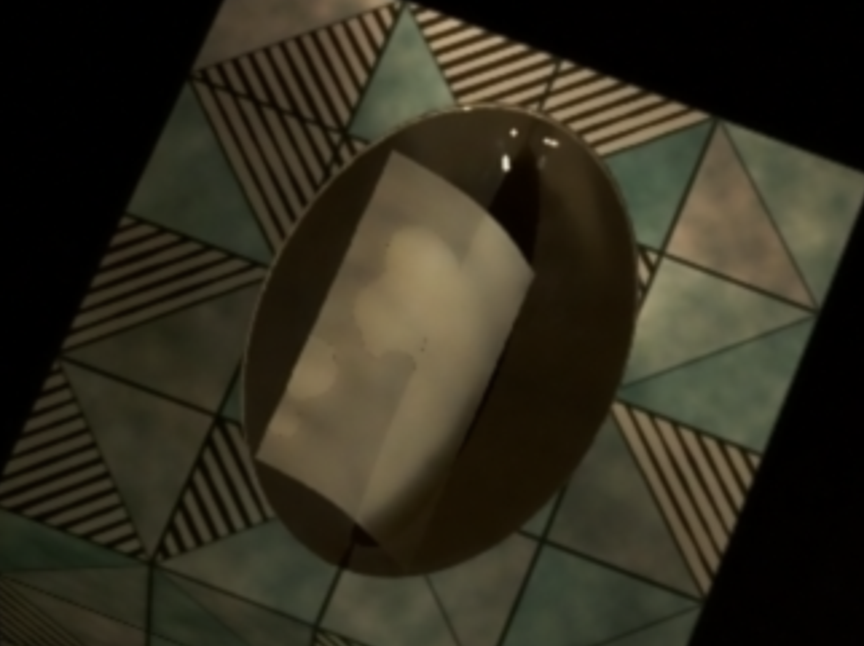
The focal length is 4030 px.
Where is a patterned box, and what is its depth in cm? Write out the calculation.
Location: (500, 398)
Opposite edges: (72, 318), (718, 573)
Apparent size = √((718 - 72)² + (573 - 318)²) = 695 px
True size ≈ 11.1 cm
Depth = focal length · true size / apparent size = 4030 · 11.1 / 695 = 64.4 cm
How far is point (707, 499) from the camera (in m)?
0.643
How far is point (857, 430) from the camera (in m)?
0.791
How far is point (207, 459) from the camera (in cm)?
63.7
